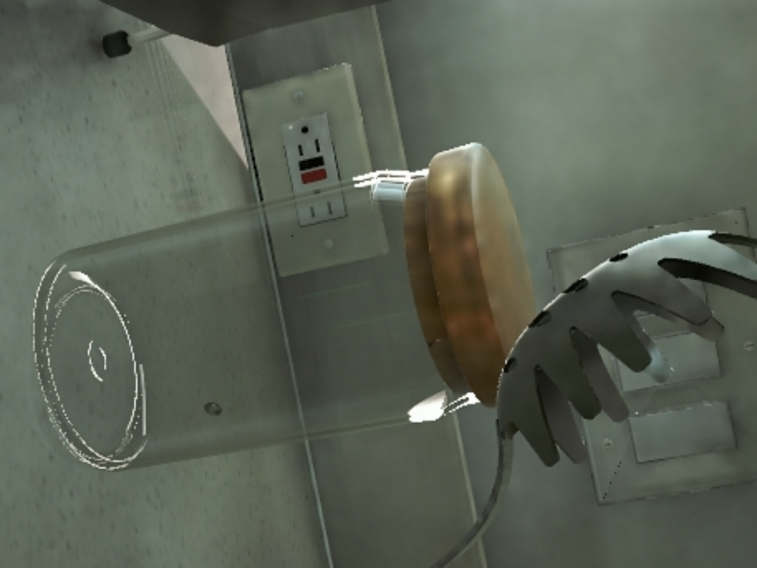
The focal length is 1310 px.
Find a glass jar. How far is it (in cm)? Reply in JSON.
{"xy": [120, 391], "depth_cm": 57.6}
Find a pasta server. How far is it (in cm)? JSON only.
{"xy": [525, 408], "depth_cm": 34.5}
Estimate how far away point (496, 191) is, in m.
0.58
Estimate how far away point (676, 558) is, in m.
0.84
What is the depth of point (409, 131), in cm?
87.6
